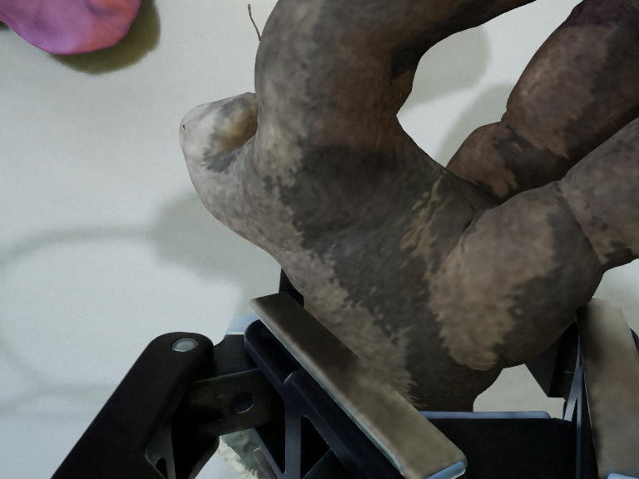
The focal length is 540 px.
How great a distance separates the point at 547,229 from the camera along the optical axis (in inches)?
4.49

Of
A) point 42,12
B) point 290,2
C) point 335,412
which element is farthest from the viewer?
point 42,12

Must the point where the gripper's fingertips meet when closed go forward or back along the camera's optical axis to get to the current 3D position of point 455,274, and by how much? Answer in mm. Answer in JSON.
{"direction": "back", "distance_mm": 49}

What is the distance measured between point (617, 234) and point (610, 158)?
1.7cm

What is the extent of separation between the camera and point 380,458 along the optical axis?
78 mm

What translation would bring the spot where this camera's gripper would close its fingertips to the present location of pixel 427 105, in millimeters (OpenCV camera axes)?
(26, -80, 88)

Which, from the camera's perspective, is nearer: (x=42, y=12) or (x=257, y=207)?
(x=257, y=207)

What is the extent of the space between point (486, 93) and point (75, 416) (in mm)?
292

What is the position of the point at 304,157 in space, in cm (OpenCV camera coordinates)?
(-0.3, -1.8, 12.0)

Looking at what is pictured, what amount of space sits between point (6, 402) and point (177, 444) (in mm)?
255

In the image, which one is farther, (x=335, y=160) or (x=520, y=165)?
(x=520, y=165)

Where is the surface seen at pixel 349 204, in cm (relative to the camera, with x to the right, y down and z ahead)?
(0.7, -0.8, 12.7)

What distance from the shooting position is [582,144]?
0.464 ft

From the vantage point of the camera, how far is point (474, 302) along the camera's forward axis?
0.395 ft

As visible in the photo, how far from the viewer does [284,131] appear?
0.12m

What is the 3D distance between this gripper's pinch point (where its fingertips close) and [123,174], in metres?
0.16

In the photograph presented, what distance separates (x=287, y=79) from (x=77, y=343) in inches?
9.67

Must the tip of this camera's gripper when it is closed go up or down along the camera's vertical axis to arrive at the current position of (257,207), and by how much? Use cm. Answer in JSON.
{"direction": "up", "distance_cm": 2.3}

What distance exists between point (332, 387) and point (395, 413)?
0.037 feet

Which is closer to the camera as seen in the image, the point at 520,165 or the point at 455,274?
the point at 455,274

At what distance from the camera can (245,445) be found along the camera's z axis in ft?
0.46

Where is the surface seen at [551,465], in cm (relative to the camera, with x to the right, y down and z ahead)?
(3.7, 3.6, 8.6)

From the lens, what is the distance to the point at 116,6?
0.20 m

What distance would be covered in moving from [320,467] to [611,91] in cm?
11.5

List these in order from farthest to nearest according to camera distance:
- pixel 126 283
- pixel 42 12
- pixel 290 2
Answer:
pixel 126 283 > pixel 42 12 > pixel 290 2

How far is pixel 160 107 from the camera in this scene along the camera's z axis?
258 mm

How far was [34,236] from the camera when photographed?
280 mm
